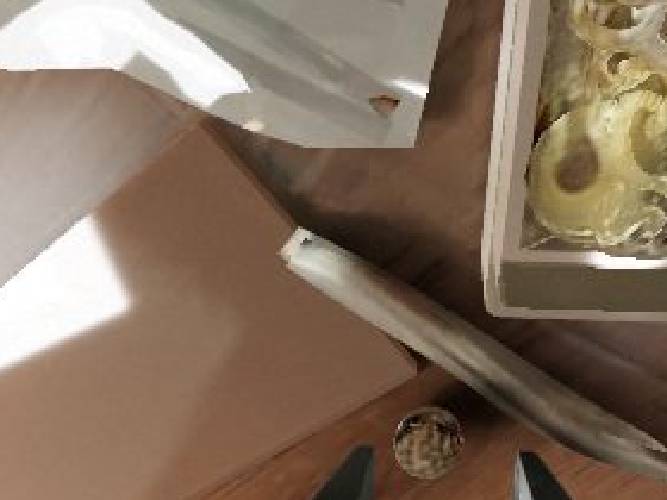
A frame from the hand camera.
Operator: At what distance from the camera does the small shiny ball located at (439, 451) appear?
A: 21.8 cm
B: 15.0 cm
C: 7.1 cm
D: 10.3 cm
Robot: D
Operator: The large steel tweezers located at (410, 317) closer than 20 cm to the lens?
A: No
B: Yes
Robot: B
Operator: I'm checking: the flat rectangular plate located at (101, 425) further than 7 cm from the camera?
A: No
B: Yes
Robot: B
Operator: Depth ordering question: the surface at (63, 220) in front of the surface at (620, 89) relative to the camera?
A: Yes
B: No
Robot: B
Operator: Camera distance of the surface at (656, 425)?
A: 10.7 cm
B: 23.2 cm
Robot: A
